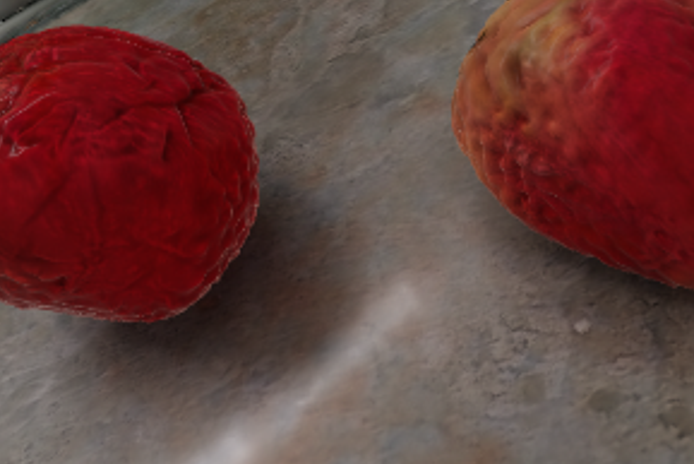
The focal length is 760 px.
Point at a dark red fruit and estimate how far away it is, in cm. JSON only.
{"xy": [133, 159], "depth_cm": 14.1}
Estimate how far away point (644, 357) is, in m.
0.150
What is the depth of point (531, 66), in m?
0.138
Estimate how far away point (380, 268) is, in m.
0.178
